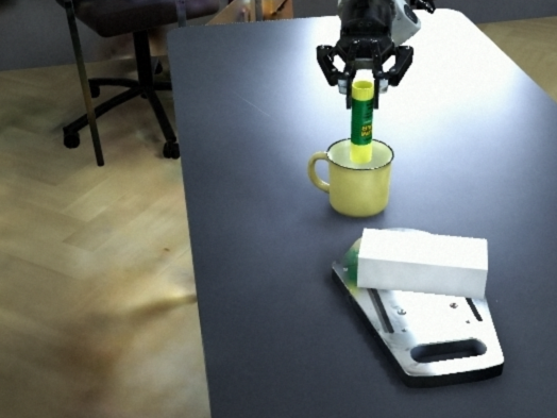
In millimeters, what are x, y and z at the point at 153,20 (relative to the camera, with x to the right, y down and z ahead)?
(-419, -631, 2719)

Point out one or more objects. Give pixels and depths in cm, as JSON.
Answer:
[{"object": "yellow cup", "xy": [355, 194], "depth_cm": 112.9}, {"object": "glue stick", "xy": [364, 134], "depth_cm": 110.5}, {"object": "silver metal plate", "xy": [382, 312], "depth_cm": 96.8}]

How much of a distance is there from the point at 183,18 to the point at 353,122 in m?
1.62

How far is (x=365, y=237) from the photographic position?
3.281 ft

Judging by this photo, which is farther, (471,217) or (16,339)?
(16,339)

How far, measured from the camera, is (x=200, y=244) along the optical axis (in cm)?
111.3

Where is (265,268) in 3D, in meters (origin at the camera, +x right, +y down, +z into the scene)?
(-0.018, 0.079, 1.062)

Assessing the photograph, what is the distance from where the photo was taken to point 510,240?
3.612 ft

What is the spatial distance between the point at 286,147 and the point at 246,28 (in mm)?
582

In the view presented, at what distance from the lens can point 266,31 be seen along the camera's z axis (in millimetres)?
1813

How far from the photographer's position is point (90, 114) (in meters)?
2.70

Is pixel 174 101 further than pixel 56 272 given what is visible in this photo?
No

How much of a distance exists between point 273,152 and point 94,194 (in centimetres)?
145.7

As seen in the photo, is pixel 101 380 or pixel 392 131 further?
pixel 101 380

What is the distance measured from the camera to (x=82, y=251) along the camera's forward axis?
2384mm

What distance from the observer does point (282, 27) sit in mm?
1834

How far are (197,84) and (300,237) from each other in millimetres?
565

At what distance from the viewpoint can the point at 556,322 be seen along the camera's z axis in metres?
0.95
